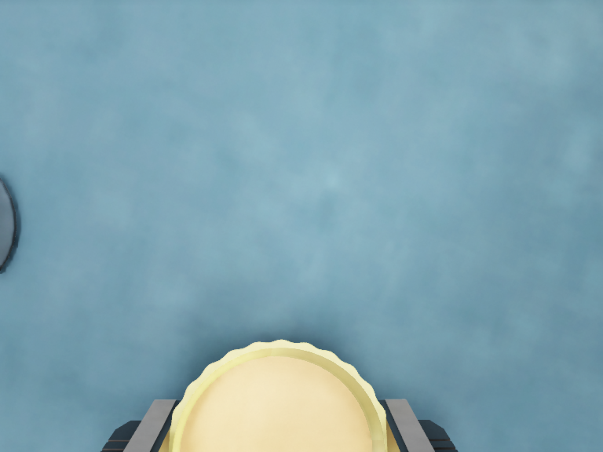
### Along the viewing direction, how far away is the surface at column 381, row 438 in centimetres? A rough figure will do. Just the number.
13

### what is distance of the surface at column 400, row 406 to the camera
I need it in centimetres. A rough figure will do. Just the number.
14

### How far away from the viewer does the surface at column 306, row 136 sit in centimetres? A rough figure will do. Just the number.
16

### Tell me how far into the scene the surface at column 370, row 318 sits, measured from the camera. I need it in centimetres. A rough figure will do. Just the number.
16

### Looking at this photo, what's the depth of the surface at column 384, row 398 in centimetres? A rough figure will do. Just the number.
17

### Camera-to-surface at column 232, row 27 range in centimetres? A rough figure will do. Just the number.
15

### Checking: how far is the surface at column 305, row 148 from my camera right now in centimetres? A rough figure will do. Just the number.
16

